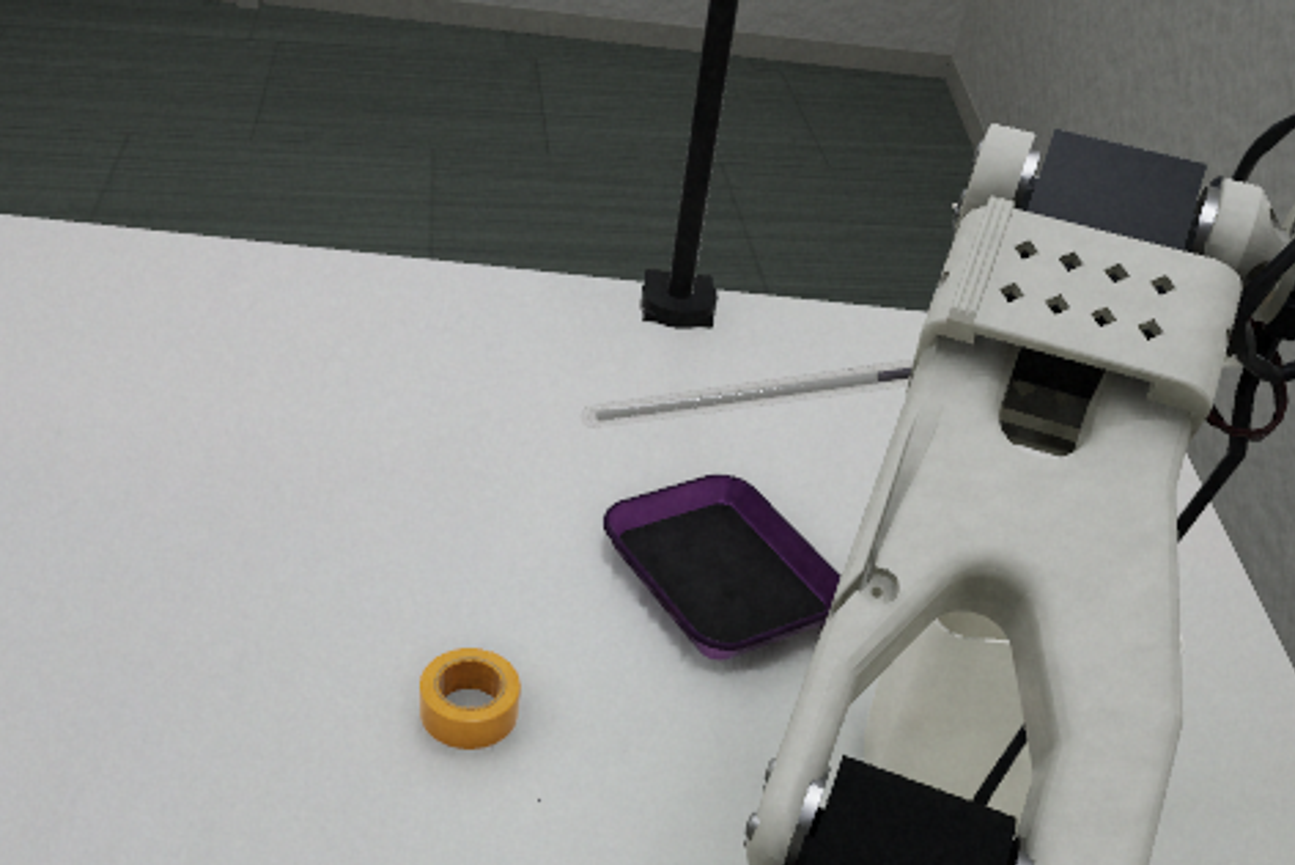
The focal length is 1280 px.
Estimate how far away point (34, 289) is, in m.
0.758
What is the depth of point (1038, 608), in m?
0.218
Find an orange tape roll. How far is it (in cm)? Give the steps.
Pixel: (432, 707)
Edge pixels: (470, 648), (470, 749)
Size in pixels = 749 − 648 = 101 px
True size ≈ 4.4 cm
Depth = focal length × true size ÷ size in pixels = 1280 × 4.4 ÷ 101 = 55.8 cm
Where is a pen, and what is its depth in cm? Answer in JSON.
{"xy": [747, 394], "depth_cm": 44.6}
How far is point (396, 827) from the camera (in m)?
0.494
